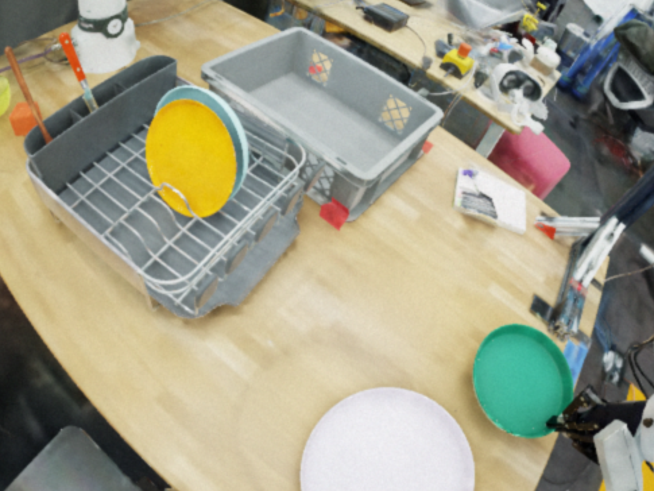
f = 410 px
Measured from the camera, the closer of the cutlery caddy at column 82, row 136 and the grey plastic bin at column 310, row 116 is the cutlery caddy.
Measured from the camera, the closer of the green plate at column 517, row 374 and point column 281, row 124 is the green plate at column 517, row 374.
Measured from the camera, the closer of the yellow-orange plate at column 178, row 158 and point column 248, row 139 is the yellow-orange plate at column 178, row 158.
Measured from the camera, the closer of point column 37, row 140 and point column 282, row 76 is point column 37, row 140.
